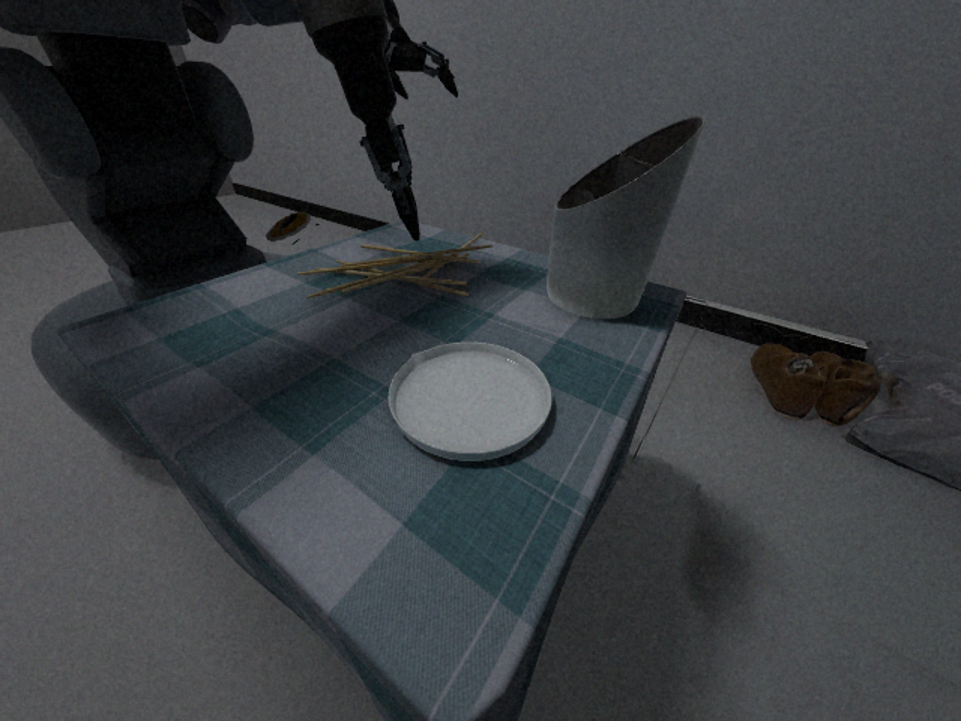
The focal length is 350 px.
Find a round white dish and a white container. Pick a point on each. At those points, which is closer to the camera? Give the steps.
Round white dish: at (514, 394), depth ≈ 27.4 cm
White container: at (610, 245), depth ≈ 32.7 cm
Compare the depths: 27.4 < 32.7
Closer to the camera: round white dish
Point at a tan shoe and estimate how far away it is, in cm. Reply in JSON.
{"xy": [793, 371], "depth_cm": 84.1}
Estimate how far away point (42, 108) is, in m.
0.420
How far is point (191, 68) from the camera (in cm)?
54.5
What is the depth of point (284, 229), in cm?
71.4
